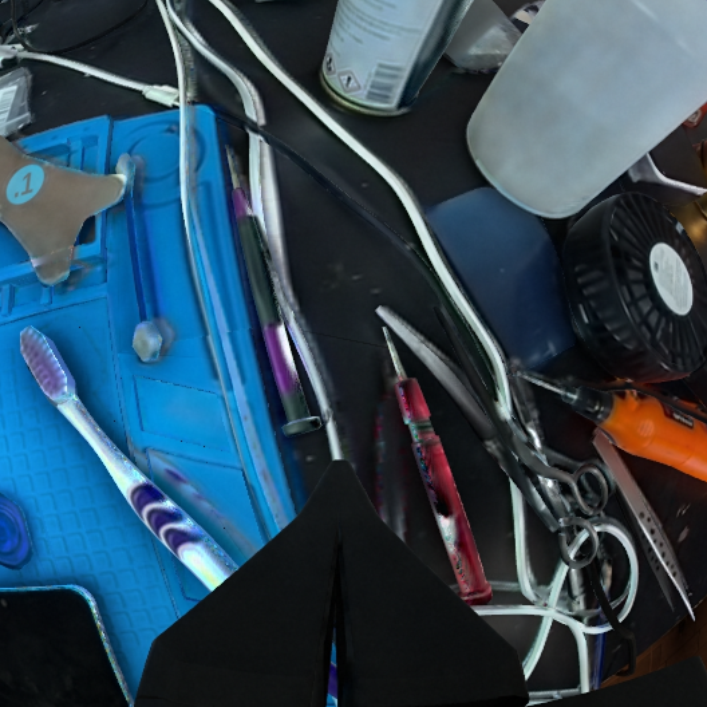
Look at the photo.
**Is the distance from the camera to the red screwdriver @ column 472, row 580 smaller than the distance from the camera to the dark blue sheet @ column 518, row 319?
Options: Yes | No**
Yes

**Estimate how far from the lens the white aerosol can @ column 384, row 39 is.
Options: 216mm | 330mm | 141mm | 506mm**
141mm

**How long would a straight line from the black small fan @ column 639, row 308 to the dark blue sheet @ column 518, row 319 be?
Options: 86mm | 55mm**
55mm

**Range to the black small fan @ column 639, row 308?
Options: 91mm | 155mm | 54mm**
155mm

